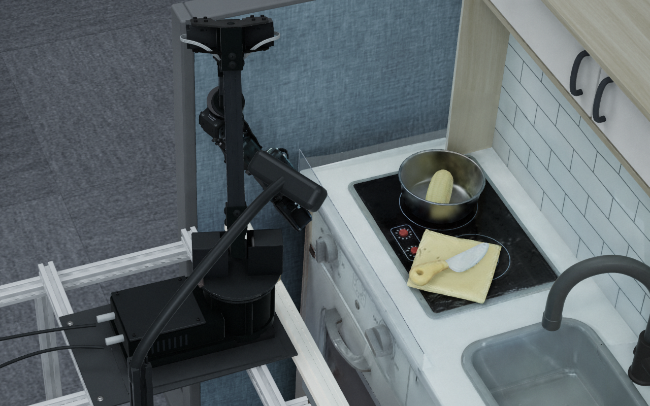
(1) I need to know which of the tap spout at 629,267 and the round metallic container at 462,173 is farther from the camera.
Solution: round metallic container
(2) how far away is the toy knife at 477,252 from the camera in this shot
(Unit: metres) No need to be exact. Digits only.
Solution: 2.0
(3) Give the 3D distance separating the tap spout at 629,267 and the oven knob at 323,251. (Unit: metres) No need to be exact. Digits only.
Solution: 0.5
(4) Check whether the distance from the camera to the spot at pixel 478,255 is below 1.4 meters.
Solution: Nope.
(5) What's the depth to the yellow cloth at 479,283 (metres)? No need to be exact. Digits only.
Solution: 2.0
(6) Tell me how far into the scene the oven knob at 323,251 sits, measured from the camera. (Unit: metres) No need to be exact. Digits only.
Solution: 2.1
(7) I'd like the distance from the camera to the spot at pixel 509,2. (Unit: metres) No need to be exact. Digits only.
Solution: 1.9
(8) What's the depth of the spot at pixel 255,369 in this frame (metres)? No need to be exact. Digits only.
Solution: 1.9
